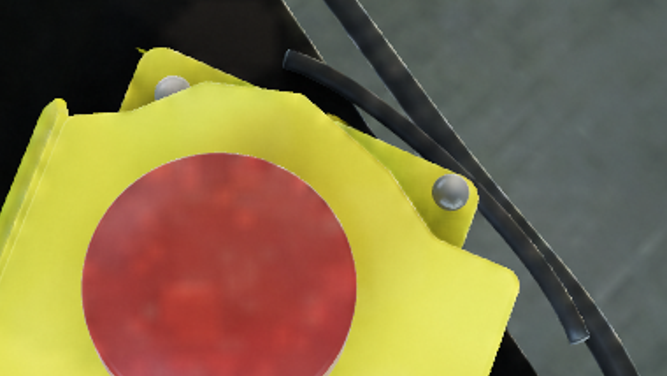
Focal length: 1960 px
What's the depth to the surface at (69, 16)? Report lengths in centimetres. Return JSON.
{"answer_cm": 37.8}
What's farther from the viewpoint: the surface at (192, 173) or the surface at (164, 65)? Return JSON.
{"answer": "surface at (164, 65)"}
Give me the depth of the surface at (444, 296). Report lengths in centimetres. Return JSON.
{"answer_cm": 31.0}
